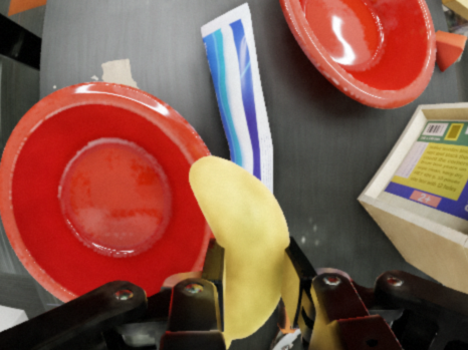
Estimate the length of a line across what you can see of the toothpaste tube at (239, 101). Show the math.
Physical span ≈ 3.3 cm
Endpoints: (218, 105), (262, 97)
Span in the image = √((262 − 218)² + (105 − 97)²) = 45 px
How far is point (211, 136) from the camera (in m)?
0.208
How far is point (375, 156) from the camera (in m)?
0.236
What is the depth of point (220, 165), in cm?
9.1
